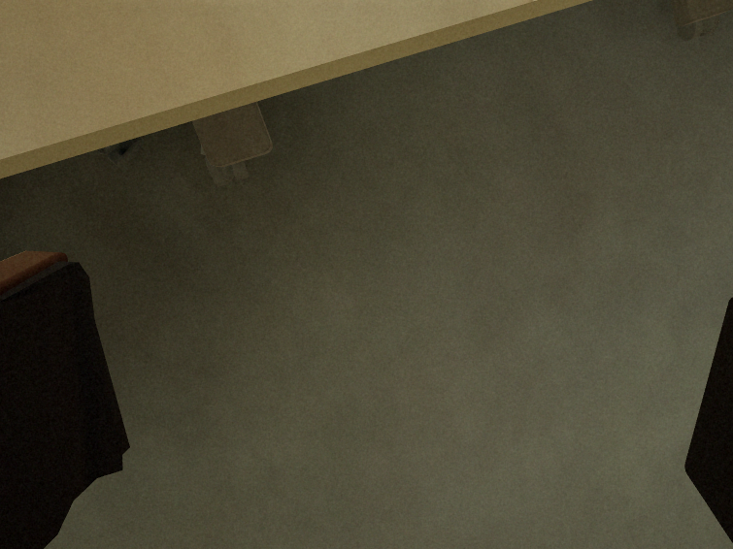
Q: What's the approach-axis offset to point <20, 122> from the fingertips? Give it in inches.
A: 3.1 in.
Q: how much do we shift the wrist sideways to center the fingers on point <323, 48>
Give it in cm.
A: Left 2.3 cm.
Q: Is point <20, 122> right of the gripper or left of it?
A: Left.
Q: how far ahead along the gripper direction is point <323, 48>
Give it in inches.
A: 3.7 in.
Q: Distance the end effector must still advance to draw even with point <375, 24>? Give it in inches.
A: 3.8 in.
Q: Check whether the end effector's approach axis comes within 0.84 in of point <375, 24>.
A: No.
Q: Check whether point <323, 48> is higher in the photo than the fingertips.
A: Yes.
